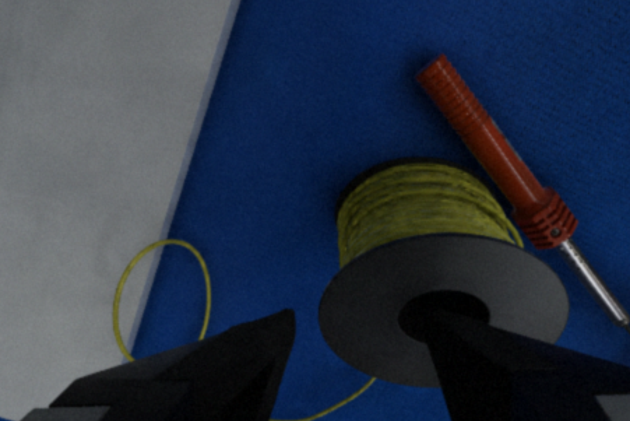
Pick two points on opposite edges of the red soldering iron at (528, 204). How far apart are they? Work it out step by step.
Actual size ≈ 2.4 cm
Edges: (512, 216), (551, 187)
Size in pixels = √((551 − 512)² + (216 − 187)²) = 49 px
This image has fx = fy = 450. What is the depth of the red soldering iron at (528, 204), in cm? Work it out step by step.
Distance = focal length × actual size / size in pixels = 450 × 2.4 / 49 = 22.0 cm
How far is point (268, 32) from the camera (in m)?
0.213
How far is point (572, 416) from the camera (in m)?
0.078
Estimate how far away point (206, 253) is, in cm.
26.3
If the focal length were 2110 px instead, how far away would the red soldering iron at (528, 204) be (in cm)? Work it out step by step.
Distance = focal length × actual size / size in pixels = 2110 × 2.4 / 49 = 103.3 cm
